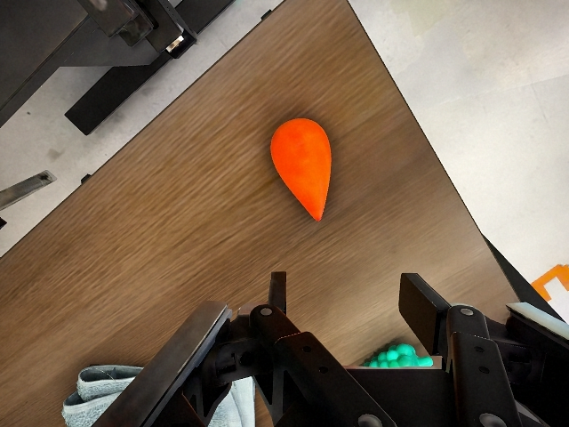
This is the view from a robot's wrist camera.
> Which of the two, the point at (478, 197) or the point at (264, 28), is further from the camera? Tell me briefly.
The point at (478, 197).
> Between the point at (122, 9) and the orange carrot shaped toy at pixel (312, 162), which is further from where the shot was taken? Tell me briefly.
The orange carrot shaped toy at pixel (312, 162) is further.
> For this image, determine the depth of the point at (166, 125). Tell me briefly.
About 22.2 cm from the camera.
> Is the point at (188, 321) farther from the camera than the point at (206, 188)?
no
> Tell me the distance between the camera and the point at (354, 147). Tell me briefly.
About 23.8 cm.
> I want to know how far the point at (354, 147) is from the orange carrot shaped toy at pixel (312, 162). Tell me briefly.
Estimated: 4.4 cm.
